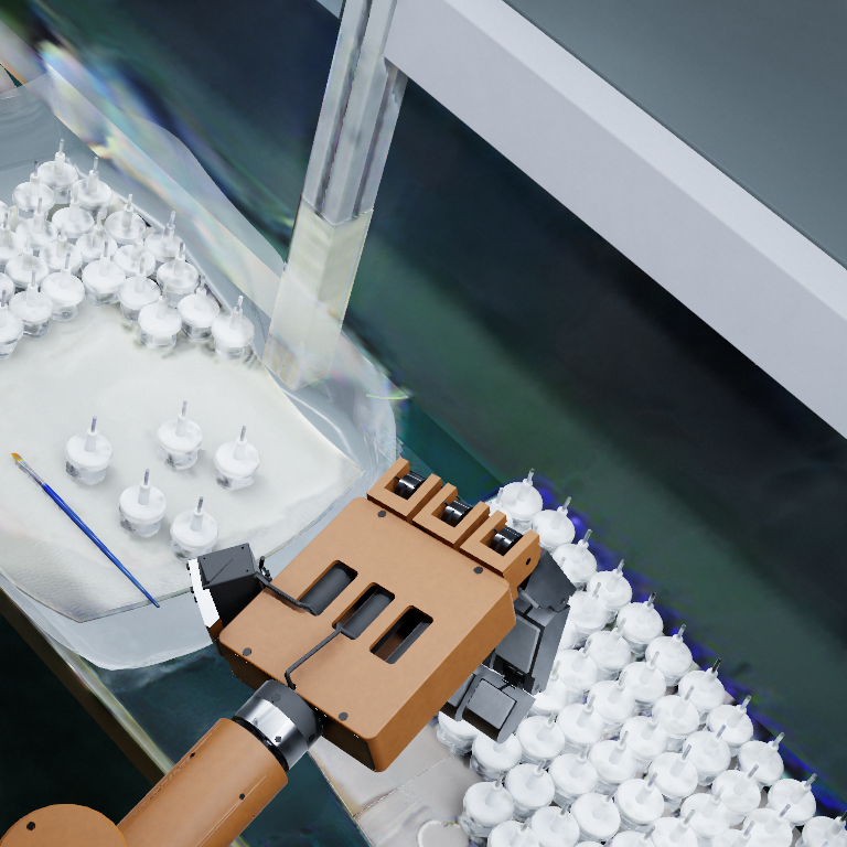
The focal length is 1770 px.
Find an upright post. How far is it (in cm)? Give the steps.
Position in the image: (354, 148)
Opposite edges: (312, 150), (383, 167)
Size in the image = √((383 − 312)² + (167 − 150)²) = 73 px
Physical size ≈ 5.6 cm
Depth = focal length × physical size / size in the image = 1770 × 5.6 / 73 = 135.8 cm
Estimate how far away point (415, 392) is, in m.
1.533
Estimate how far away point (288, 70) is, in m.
1.799
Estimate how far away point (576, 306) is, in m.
1.658
